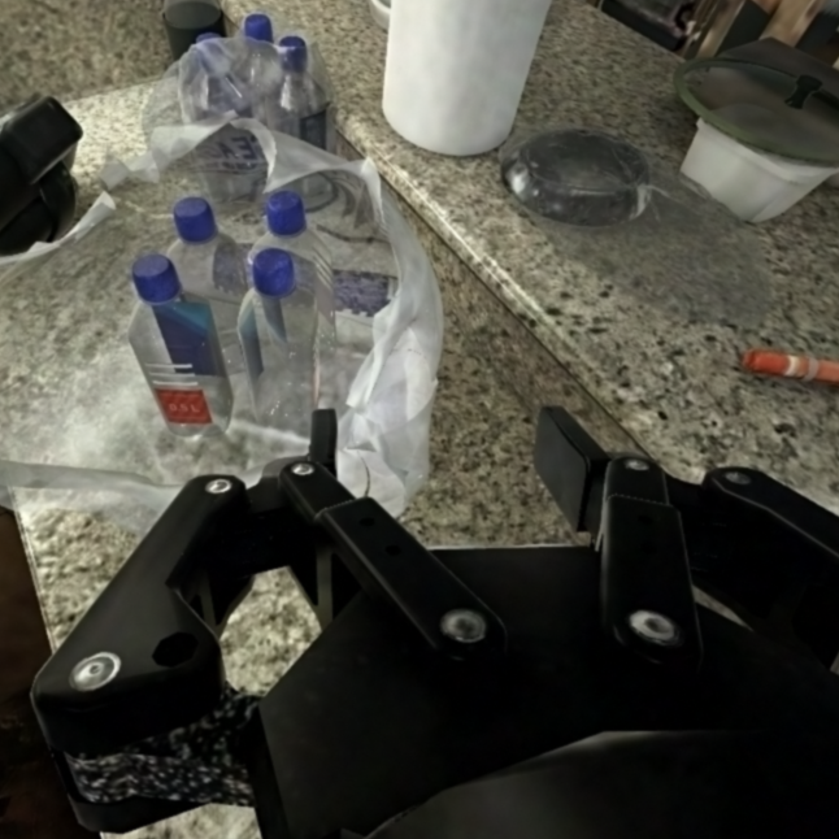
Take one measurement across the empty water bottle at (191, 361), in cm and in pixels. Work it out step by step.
Physical size ≈ 6.9 cm
Endpoints: (142, 373), (223, 354)
Size in the image = √((223 − 142)² + (373 − 354)²) = 83 px
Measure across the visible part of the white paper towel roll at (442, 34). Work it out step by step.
Physical size ≈ 14.6 cm
Endpoints: (388, 30), (537, 43)
Size in the image = √((537 − 388)² + (43 − 30)²) = 150 px
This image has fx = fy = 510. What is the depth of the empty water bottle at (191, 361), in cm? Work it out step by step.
Depth = focal length × physical size / size in the image = 510 × 6.9 / 83 = 42.4 cm
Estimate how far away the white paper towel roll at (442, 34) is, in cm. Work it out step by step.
Depth = focal length × physical size / size in the image = 510 × 14.6 / 150 = 49.6 cm
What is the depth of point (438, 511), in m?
0.468
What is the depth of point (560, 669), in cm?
7.0
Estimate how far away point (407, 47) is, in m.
0.495
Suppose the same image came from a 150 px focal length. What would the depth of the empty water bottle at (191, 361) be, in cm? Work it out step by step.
Depth = focal length × physical size / size in the image = 150 × 6.9 / 83 = 12.5 cm
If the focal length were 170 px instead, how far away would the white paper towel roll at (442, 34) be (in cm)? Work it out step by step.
Depth = focal length × physical size / size in the image = 170 × 14.6 / 150 = 16.5 cm
